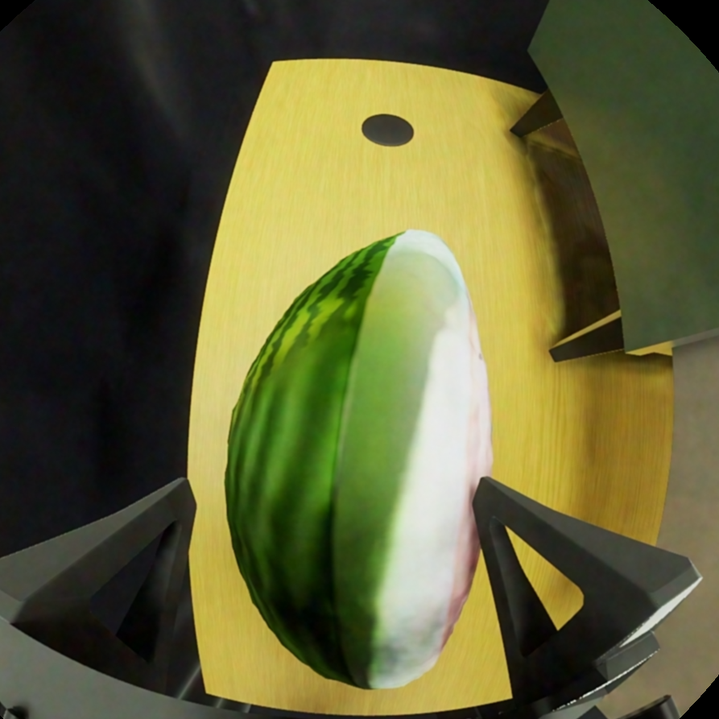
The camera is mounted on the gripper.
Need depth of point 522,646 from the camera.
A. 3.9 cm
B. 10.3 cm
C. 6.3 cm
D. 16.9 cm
C

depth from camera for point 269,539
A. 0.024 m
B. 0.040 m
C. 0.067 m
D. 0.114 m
D

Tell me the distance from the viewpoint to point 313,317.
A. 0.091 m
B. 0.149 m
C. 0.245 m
B

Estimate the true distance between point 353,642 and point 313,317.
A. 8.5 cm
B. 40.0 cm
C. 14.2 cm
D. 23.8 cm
C

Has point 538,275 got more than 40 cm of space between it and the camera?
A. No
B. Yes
A

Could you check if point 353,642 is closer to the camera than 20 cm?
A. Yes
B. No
A

